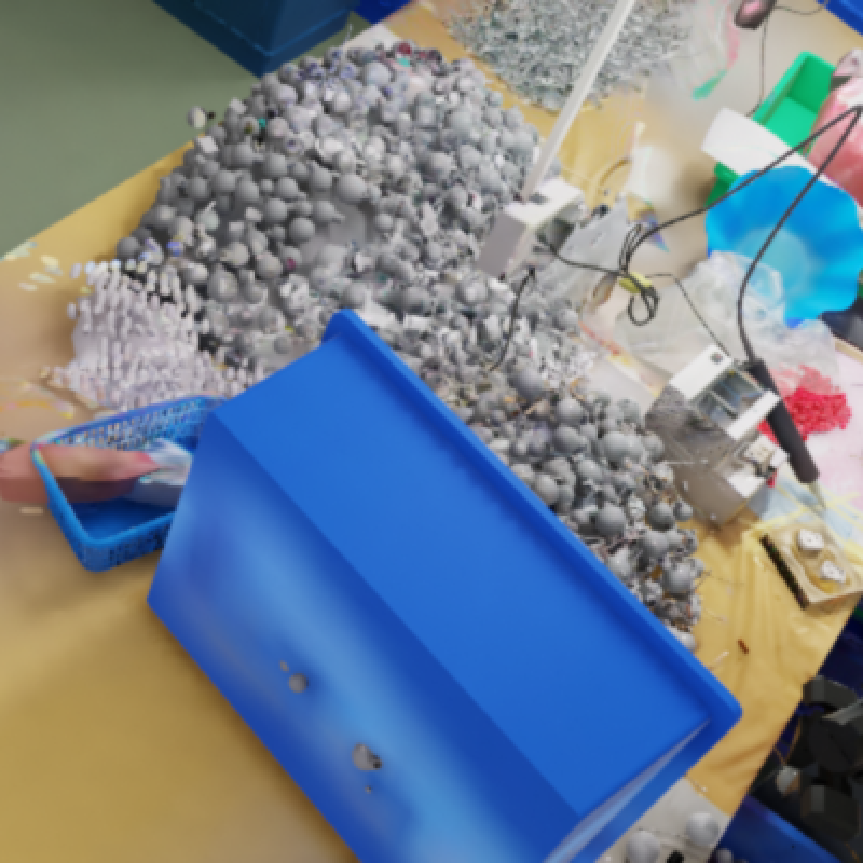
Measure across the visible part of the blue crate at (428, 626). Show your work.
Actual size ~ 60.9 cm
Endpoints: (204, 425), (612, 845)
Size in pixels = sqrt((612 - 204)**2 + (845 - 425)**2) = 586 px
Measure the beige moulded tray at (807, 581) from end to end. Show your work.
Actual size ~ 12.2 cm
Endpoints: (788, 524), (836, 601)
Size in pixels = sqrt((836 - 788)**2 + (601 - 524)**2) = 91 px
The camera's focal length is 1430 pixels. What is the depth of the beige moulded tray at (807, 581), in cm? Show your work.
Distance = focal length * actual size / size in pixels = 1430 * 12.2 / 91 = 191.7 cm
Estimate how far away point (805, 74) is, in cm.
262.3
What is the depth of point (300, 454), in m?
1.352
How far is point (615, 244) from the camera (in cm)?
209.5
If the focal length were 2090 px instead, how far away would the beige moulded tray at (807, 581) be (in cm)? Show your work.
Distance = focal length * actual size / size in pixels = 2090 * 12.2 / 91 = 280.2 cm
